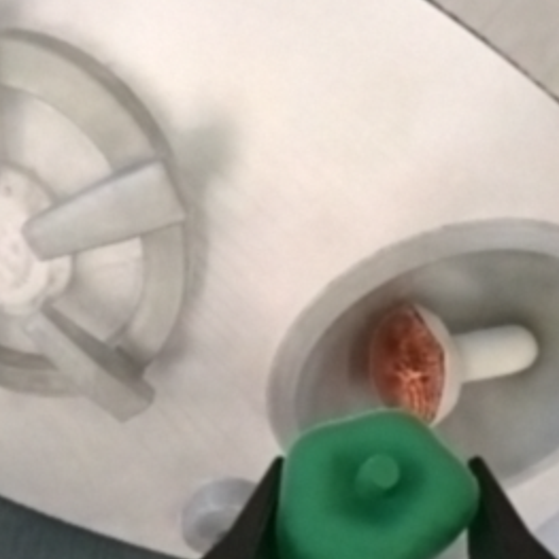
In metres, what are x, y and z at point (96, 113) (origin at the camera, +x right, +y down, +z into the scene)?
(-0.049, -0.043, 0.125)

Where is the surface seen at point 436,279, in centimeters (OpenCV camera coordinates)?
(7.3, 0.0, 22.9)

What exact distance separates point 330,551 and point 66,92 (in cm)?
12.3

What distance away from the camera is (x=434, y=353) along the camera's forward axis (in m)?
0.202

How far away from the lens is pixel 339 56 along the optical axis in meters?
0.125

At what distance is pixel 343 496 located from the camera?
92 mm

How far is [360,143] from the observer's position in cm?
13.8

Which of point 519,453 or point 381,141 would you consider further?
point 519,453

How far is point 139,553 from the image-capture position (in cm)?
31.2

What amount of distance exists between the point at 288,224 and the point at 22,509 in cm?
28.4

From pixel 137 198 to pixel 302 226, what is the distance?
2.06 inches

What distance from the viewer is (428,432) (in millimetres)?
99

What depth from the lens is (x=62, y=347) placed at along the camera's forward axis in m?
0.150

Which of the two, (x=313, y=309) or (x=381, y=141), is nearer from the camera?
(x=381, y=141)

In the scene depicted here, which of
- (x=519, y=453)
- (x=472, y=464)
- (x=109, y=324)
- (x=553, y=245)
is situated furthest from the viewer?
(x=519, y=453)

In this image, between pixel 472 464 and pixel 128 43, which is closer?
pixel 472 464

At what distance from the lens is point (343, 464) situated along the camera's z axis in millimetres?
97

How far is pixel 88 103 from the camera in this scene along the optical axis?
0.405 feet

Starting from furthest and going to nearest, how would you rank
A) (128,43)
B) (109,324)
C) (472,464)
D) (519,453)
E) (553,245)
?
(519,453) → (109,324) → (553,245) → (128,43) → (472,464)

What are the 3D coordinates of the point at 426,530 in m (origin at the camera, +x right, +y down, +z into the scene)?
(0.025, 0.046, 0.083)

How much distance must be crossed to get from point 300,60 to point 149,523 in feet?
0.769

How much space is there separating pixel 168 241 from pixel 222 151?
2.9 cm

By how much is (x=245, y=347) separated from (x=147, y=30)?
0.354 ft
